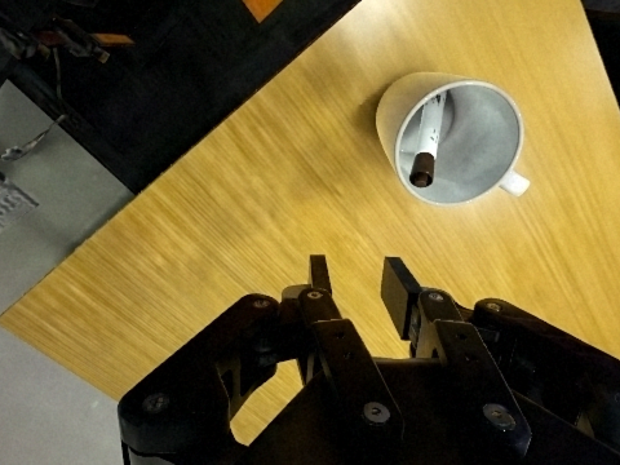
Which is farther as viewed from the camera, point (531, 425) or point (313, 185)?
point (313, 185)

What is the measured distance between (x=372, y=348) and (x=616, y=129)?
0.379m

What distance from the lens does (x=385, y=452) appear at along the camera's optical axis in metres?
0.070

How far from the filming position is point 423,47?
33.8 centimetres

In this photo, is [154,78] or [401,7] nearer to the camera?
[401,7]

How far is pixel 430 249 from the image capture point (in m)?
0.442

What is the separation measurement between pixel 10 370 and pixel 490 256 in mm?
782

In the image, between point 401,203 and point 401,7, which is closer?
point 401,7

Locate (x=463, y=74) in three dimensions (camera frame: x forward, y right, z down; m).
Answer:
(0.349, 0.146, -0.151)

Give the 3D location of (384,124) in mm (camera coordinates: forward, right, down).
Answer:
(302, 61, -89)

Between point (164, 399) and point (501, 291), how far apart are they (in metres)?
0.482

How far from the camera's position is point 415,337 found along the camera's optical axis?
13.5 cm

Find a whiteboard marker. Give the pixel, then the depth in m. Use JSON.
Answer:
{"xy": [433, 114], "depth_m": 0.314}

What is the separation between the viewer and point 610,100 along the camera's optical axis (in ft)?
1.183

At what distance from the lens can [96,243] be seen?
0.438 meters

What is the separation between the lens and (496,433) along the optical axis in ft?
0.235

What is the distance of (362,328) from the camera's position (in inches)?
19.79

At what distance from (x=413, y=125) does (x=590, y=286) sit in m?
0.326
